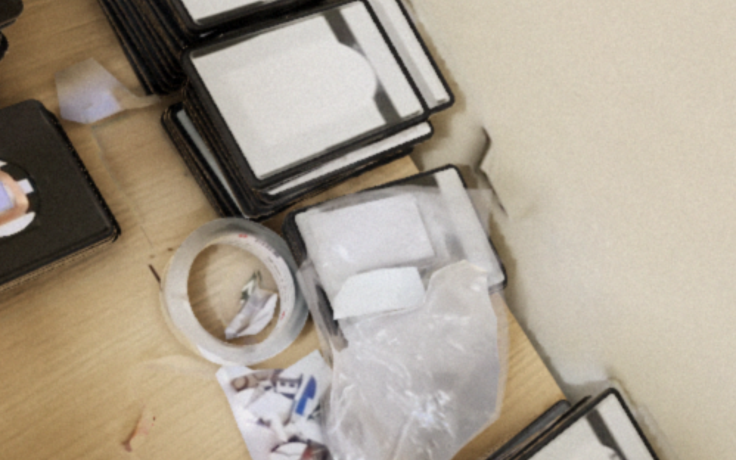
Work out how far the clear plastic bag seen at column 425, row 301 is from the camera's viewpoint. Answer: 62 centimeters
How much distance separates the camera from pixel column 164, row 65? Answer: 67 centimeters
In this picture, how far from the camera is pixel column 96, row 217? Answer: 62 centimeters
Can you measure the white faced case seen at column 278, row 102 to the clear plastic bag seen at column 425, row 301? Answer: 16 centimeters
